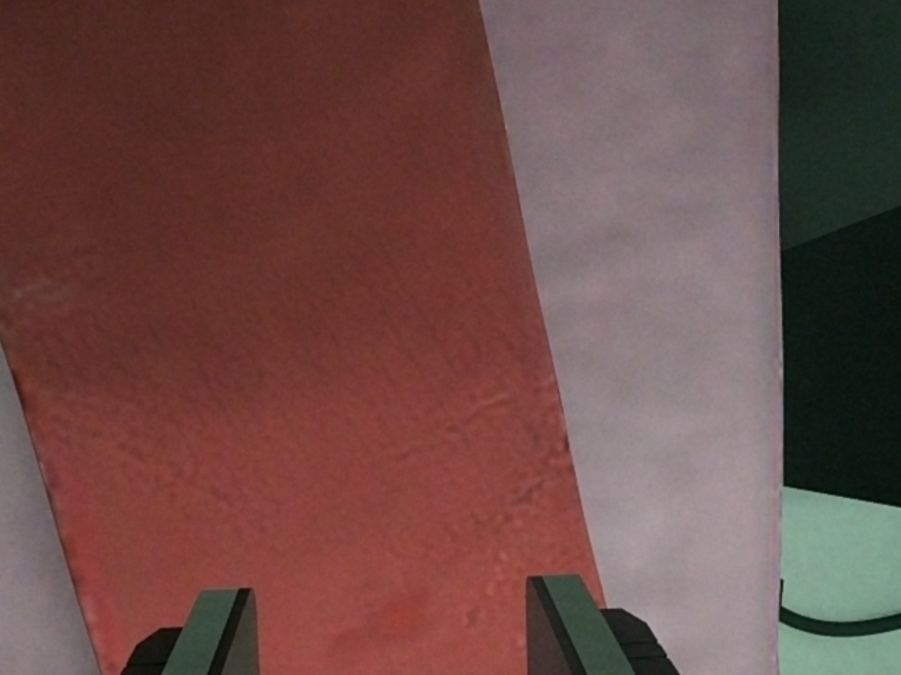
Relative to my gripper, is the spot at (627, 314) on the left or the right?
right
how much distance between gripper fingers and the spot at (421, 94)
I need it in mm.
roughly 126 millimetres
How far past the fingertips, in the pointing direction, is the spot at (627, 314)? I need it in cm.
roughly 19.8 centimetres
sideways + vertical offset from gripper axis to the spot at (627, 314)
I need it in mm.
right: 75 millimetres and up: 20 millimetres
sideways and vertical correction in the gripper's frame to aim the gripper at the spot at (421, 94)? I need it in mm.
right: 8 millimetres and up: 80 millimetres
